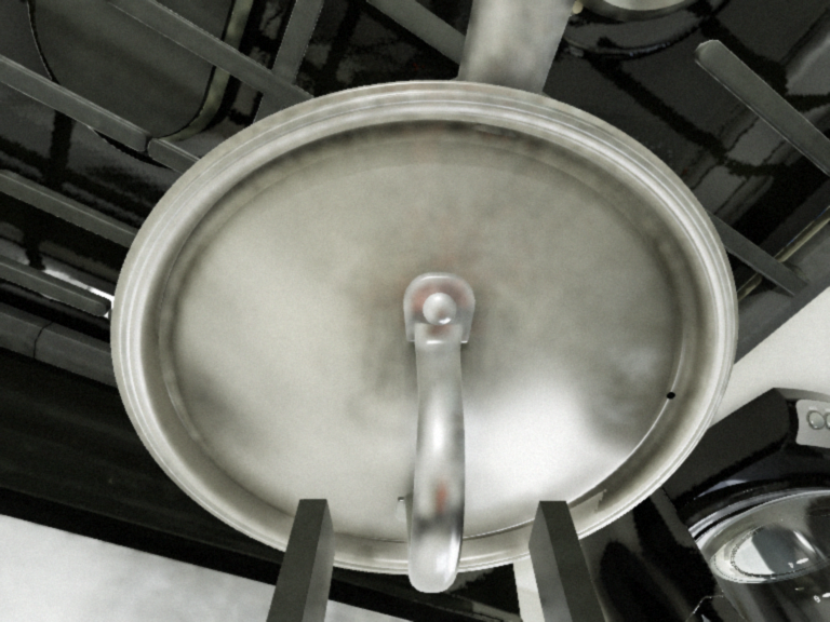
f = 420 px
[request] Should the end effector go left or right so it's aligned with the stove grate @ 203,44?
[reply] Should be left.
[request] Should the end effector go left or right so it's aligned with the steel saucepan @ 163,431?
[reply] Should be left.
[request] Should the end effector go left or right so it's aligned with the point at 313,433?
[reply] Should be left.
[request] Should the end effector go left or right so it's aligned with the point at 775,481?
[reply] Should be right.
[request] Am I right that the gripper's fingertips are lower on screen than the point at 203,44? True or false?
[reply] True.
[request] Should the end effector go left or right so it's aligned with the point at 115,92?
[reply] Should be left.
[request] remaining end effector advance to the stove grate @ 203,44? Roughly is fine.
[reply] 13 centimetres more.
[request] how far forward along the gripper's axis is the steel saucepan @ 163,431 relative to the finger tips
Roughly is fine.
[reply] 3 centimetres or so.
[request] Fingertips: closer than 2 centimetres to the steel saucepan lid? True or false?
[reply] false
